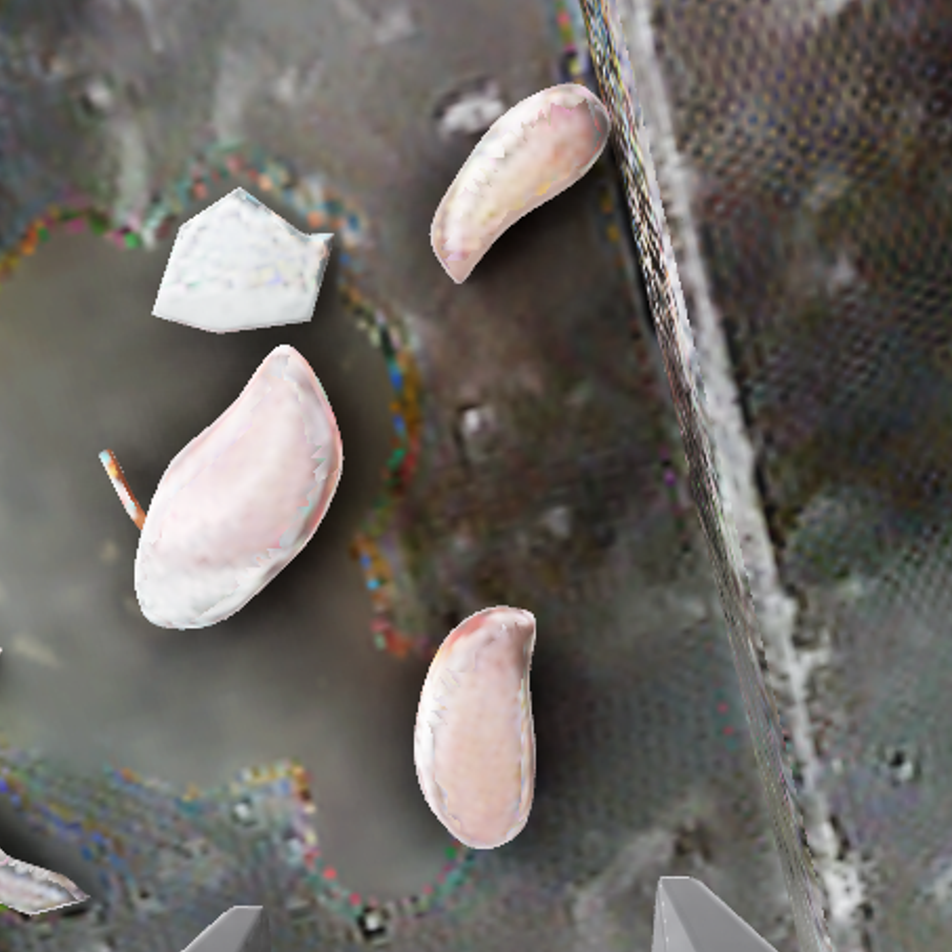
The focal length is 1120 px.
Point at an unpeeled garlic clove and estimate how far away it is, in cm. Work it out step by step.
Location: (459, 780)
Edges: (474, 614), (474, 846)
Span in the image = 846 - 614 = 232 px
Physical span ≈ 2.7 cm
Depth = focal length · physical span / span in the image = 1120 · 2.7 / 232 = 13.0 cm
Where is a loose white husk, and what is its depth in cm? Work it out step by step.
Location: (251, 255)
Edges: (174, 243), (319, 292)
Span in the image = √((319 - 174)² + (292 - 243)²) = 153 px
Physical span ≈ 1.6 cm
Depth = focal length · physical span / span in the image = 1120 · 1.6 / 153 = 11.7 cm
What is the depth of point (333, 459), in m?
0.12
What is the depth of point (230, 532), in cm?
11.7
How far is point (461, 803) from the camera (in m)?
0.13
